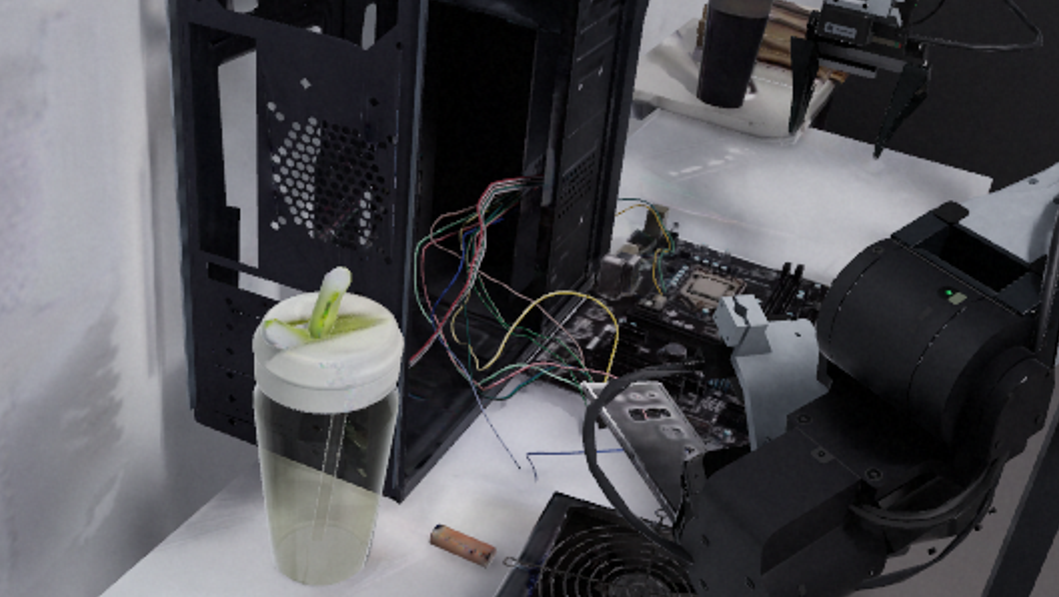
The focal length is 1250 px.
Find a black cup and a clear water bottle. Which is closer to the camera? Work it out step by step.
Black cup: at (731, 63), depth: about 155.9 cm
Clear water bottle: at (301, 457), depth: about 73.9 cm
Compare the depths: 73.9 < 155.9
Closer to the camera: clear water bottle
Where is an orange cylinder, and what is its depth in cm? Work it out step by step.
Pixel: (457, 539)
Opposite edges: (432, 532), (493, 558)
Size in pixels = sqrt((493 - 432)^2 + (558 - 532)^2) = 66 px
Real size: about 4.6 cm
Depth = focal length * real size / size in pixels = 1250 * 4.6 / 66 = 87.1 cm
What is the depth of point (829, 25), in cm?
99.8
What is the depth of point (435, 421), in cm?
97.2
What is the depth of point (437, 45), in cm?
111.5
